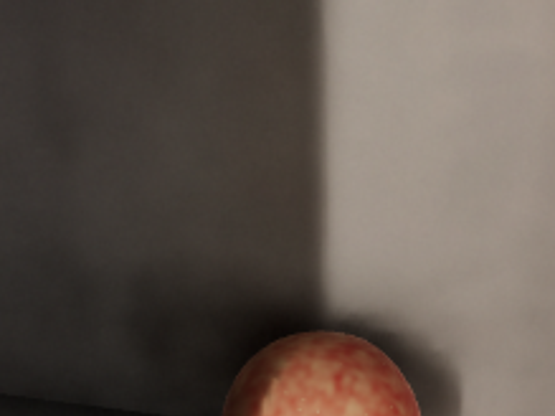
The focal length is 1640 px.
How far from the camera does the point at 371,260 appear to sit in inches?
25.42

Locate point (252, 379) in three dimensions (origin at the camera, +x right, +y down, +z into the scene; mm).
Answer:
(-10, 67, 641)

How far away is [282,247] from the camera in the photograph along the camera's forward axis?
651mm

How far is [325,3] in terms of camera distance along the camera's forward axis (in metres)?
0.572

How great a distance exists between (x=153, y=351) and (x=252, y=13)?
0.186m

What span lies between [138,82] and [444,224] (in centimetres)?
12.8

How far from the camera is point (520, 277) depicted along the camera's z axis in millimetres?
636

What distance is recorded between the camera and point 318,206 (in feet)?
2.077

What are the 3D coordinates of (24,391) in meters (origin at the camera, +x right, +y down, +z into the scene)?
(-0.115, 0.083, 0.741)

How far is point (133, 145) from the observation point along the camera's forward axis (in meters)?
0.632

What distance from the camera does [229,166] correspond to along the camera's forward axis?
2.063ft

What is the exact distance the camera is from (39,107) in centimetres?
62.9

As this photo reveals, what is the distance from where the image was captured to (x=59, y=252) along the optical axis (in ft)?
2.223

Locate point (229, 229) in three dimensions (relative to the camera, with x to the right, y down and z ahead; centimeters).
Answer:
(-1.9, 0.9, 65.0)

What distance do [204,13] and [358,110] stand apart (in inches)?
2.61

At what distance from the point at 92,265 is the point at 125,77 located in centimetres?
10.1
